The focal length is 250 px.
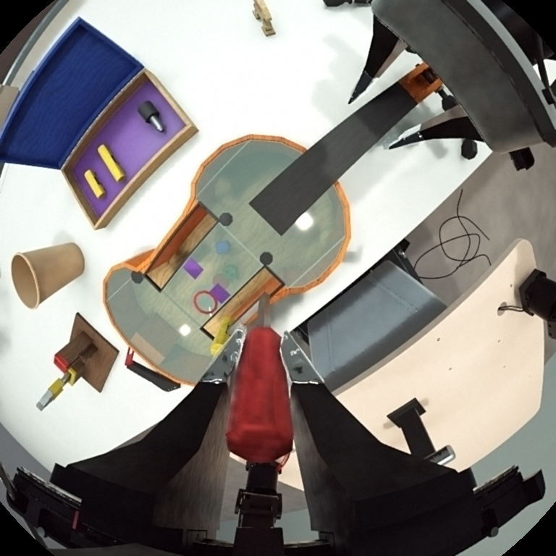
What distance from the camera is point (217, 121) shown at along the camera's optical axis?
209mm

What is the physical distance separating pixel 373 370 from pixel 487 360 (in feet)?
0.784

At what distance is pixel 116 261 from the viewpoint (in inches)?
10.34

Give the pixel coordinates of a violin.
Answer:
(272,237)

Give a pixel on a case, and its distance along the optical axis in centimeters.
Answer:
(56, 117), 14.3 centimeters

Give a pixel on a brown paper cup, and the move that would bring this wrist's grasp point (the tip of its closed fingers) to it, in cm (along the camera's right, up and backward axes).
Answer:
[53, 274], offset (-25.5, 3.1, -10.0)

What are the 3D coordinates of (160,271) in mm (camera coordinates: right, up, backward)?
(-133, 7, -256)

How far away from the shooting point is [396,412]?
341mm

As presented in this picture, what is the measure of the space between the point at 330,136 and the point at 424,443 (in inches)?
16.33

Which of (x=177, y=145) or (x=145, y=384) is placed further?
(x=145, y=384)

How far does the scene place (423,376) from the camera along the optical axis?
32.1 centimetres

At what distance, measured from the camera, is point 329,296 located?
0.264 m

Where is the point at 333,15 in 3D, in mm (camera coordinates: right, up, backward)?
(62, 293, -156)

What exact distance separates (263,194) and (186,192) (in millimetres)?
112

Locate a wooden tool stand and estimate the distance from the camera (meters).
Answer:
(95, 351), 0.296 meters

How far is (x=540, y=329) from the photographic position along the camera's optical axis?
0.289 metres

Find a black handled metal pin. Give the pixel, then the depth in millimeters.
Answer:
(153, 116), 190 millimeters

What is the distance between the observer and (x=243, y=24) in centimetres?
16.5

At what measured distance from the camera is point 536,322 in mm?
284

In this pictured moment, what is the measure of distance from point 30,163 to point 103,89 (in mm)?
118

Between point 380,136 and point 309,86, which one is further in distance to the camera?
point 309,86

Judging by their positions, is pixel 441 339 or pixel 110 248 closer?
pixel 110 248

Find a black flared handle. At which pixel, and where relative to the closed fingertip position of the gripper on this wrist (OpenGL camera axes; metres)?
[158,378], offset (-0.156, -0.111, -0.187)
